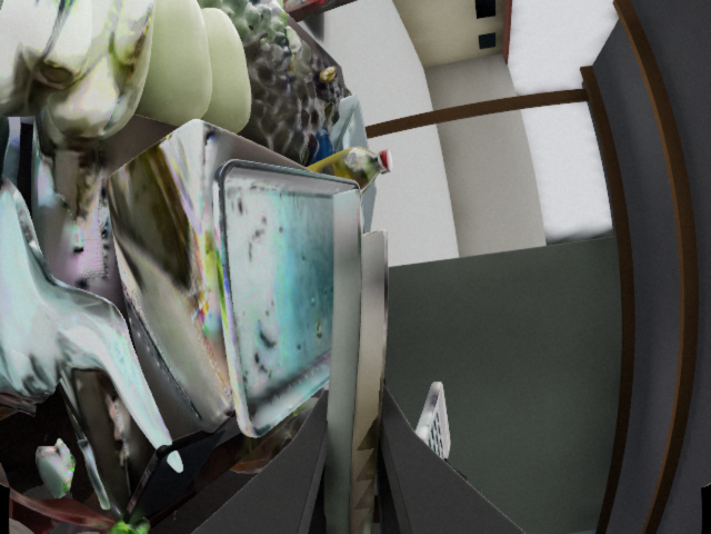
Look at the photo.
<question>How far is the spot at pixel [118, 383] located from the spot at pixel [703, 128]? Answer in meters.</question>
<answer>1.794 metres</answer>
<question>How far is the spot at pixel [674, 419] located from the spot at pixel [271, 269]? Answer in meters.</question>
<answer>1.985 metres</answer>
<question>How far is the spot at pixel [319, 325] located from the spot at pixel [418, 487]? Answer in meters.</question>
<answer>0.305 metres</answer>
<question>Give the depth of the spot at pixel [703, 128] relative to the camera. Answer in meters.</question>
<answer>0.862 metres</answer>
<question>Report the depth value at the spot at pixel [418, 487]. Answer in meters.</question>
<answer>0.060 metres</answer>
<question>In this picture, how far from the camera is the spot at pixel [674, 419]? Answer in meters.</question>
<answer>1.151 metres</answer>
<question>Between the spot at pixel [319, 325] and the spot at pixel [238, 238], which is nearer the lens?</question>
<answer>The spot at pixel [238, 238]</answer>
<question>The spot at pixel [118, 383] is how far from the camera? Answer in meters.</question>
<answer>0.233 metres</answer>
